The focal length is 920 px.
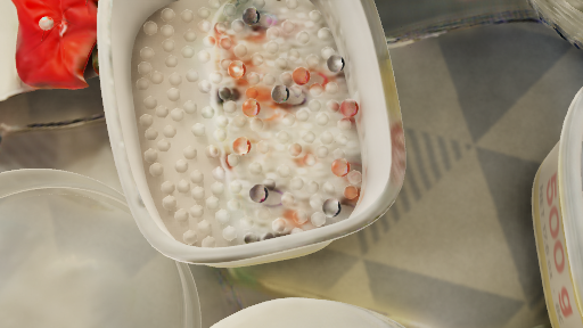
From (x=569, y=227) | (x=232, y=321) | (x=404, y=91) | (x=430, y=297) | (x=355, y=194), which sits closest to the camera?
(x=232, y=321)

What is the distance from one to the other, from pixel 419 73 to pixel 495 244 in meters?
0.094

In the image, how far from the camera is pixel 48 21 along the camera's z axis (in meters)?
0.405

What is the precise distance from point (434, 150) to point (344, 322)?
0.581 ft

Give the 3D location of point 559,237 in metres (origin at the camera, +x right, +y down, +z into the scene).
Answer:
(0.112, 0.031, 0.386)

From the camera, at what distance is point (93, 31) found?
1.350 ft

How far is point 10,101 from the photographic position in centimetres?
45.4

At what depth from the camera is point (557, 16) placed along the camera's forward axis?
0.432m

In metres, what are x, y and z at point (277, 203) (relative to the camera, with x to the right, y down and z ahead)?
(-0.006, 0.016, 0.376)

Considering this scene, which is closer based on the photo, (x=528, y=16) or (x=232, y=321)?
(x=232, y=321)

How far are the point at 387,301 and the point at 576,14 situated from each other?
0.507ft

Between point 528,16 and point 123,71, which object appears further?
point 528,16

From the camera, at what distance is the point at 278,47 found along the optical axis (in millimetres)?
394

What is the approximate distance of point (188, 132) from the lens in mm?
383

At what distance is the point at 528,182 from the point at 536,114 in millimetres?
36

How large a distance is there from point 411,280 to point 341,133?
3.61 inches

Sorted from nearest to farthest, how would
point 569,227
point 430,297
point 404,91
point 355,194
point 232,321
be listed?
point 232,321 < point 569,227 < point 355,194 < point 430,297 < point 404,91

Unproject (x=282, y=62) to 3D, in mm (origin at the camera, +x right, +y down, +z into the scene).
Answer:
(-4, -43, 392)

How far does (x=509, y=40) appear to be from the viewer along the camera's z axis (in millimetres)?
476

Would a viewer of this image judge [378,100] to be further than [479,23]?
No

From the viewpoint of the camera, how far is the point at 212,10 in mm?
400

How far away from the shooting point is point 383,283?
0.435 metres

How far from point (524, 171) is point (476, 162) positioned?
0.078 ft
